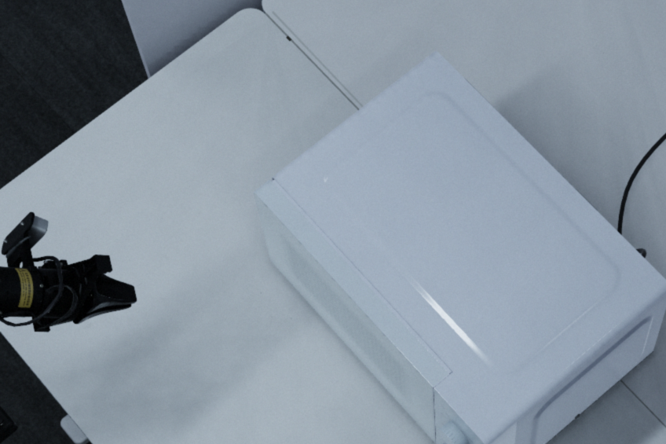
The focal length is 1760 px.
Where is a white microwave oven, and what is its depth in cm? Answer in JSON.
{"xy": [469, 305], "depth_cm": 217.7}
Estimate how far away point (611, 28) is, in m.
2.621
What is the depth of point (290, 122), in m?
2.575
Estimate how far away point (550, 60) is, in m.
2.603
